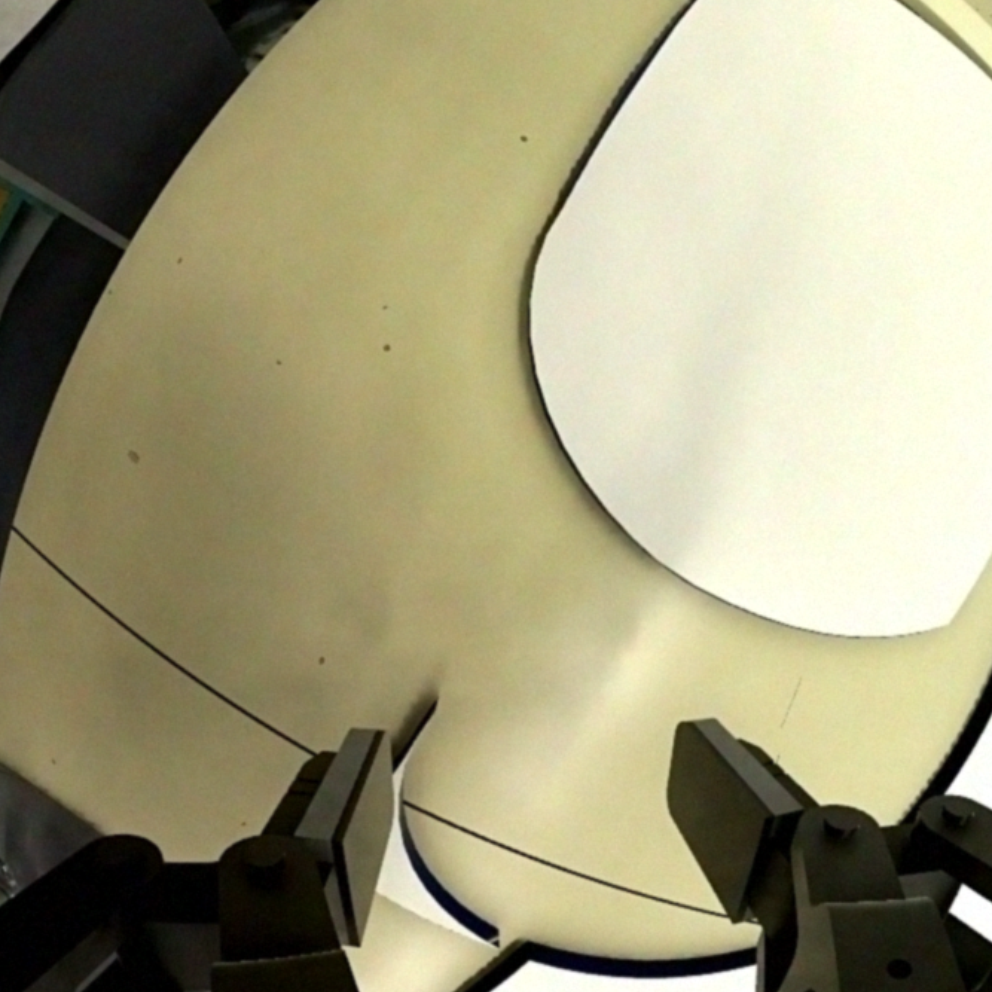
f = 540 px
Is the TCP nearer the surface at (649, 481) or the surface at (463, 170)? Answer in JSON.

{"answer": "surface at (649, 481)"}

Move the jaws to point at the surface at (684, 439): how far each way in centimetres? Answer in JSON. Positive means left and down.

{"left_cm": -3.9, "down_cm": -6.6}

Along the gripper's forward direction, how far do the fingertips have left to the surface at (684, 439) in centimetres? Answer in JSON.

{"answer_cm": 3.6}

